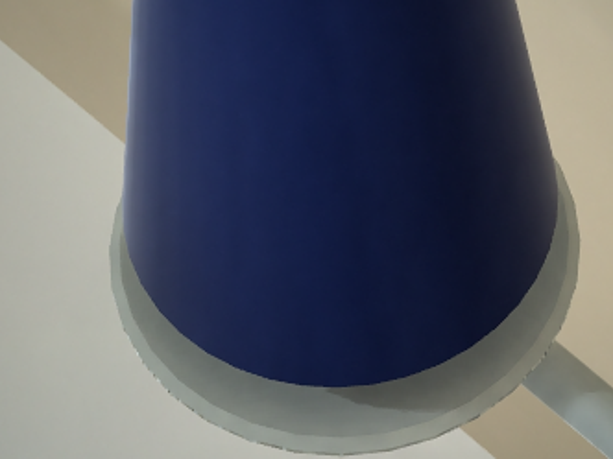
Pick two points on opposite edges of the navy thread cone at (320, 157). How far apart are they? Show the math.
Real size ≈ 7.2 cm
Endpoints: (123, 157), (553, 157)
Size in the image = 553 − 123 = 430 px
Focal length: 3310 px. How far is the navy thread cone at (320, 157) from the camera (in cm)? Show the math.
Distance from the camera = focal length × real size / size in the image = 3310 × 7.2 / 430 = 55.4 cm
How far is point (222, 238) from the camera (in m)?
0.533
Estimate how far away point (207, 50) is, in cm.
50.0
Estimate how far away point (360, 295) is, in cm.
53.8
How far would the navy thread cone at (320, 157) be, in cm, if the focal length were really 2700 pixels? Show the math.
Distance from the camera = focal length × real size / size in the image = 2700 × 7.2 / 430 = 45.2 cm
